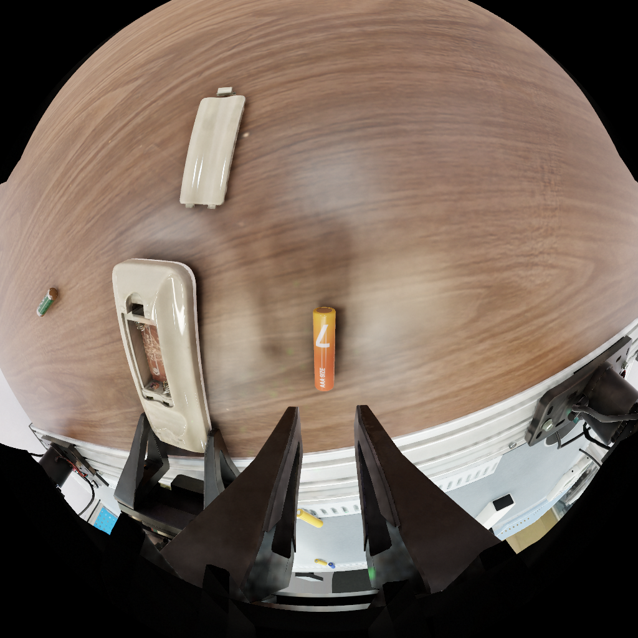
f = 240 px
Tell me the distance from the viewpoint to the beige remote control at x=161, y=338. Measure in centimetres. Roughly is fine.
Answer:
Maybe 10 cm.
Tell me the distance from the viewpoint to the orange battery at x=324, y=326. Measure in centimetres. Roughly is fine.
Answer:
Maybe 11 cm.
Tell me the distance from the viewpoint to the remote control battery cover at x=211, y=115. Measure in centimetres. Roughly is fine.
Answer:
Maybe 8 cm.
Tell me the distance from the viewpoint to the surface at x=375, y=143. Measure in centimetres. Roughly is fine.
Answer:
Maybe 9 cm.
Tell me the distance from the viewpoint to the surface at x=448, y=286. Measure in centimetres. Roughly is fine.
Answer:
Maybe 11 cm.
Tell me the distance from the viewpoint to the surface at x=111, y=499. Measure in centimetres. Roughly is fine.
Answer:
Maybe 29 cm.
